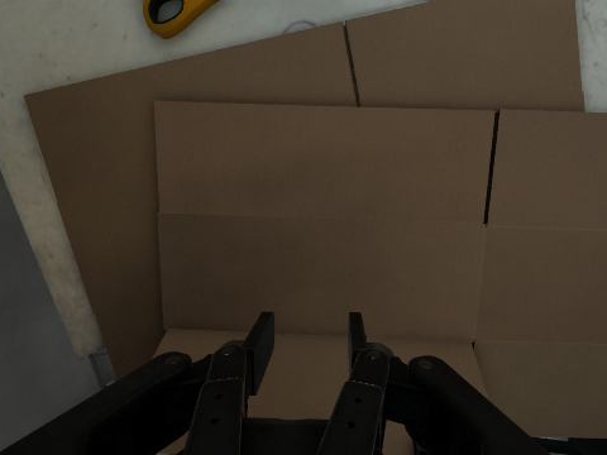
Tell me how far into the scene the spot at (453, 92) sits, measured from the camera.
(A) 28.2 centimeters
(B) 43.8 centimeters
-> (A)
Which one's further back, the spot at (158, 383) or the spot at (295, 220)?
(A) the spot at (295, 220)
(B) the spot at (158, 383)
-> (A)
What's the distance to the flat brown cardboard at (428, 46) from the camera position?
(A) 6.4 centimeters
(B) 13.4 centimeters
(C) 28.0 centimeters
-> (C)
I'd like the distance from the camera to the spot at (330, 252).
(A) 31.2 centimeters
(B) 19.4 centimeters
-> (A)
